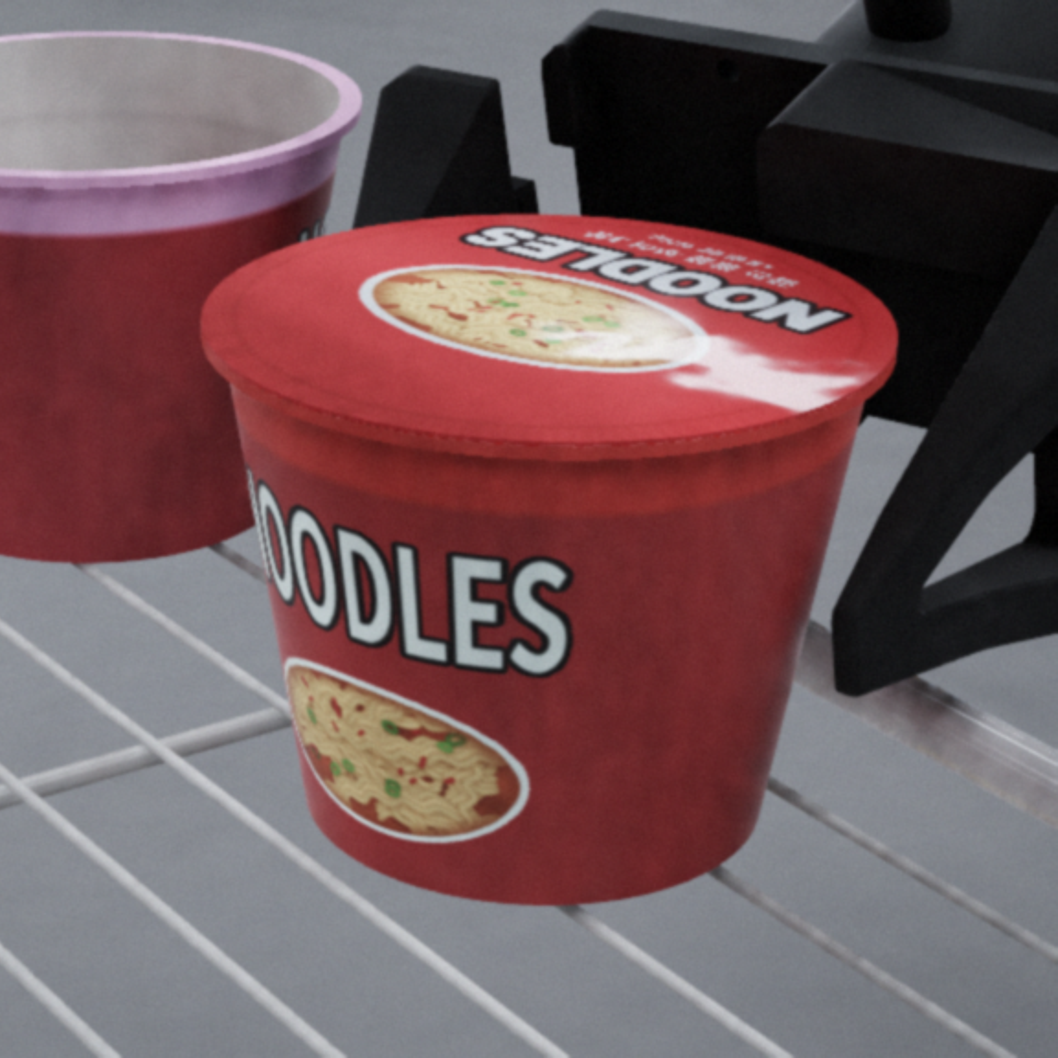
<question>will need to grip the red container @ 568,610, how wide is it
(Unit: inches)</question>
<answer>2.9 in.</answer>
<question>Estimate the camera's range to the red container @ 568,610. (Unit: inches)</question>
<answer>15.0 in.</answer>
